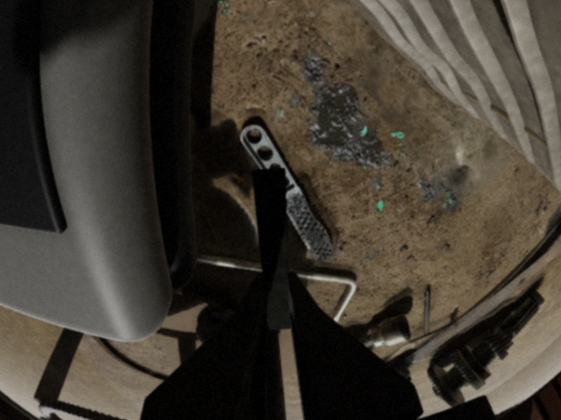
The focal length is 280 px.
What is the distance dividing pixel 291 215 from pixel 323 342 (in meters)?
0.287

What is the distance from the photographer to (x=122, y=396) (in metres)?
0.758

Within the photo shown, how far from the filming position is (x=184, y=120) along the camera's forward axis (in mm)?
213

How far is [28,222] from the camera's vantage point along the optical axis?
4.54 inches

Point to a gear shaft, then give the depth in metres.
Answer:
(454, 380), 0.572 metres

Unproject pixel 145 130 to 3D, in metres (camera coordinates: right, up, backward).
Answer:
(-0.083, 0.049, -0.152)

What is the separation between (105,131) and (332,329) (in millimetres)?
135

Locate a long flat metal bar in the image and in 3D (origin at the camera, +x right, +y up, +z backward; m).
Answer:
(446, 333), at (0.410, -0.309, -0.553)

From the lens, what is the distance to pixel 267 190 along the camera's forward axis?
0.301 feet

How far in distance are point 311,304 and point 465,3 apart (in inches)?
5.81

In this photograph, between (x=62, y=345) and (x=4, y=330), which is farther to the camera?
(x=4, y=330)

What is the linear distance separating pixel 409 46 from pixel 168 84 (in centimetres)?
20.2

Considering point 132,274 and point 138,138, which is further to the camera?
point 132,274

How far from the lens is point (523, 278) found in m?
0.470

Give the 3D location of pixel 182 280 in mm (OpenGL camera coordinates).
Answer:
(-102, -73, -270)

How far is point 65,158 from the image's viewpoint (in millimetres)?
109

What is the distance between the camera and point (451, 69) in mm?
175

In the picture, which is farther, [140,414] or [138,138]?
[140,414]

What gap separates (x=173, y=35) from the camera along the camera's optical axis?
6.36 inches
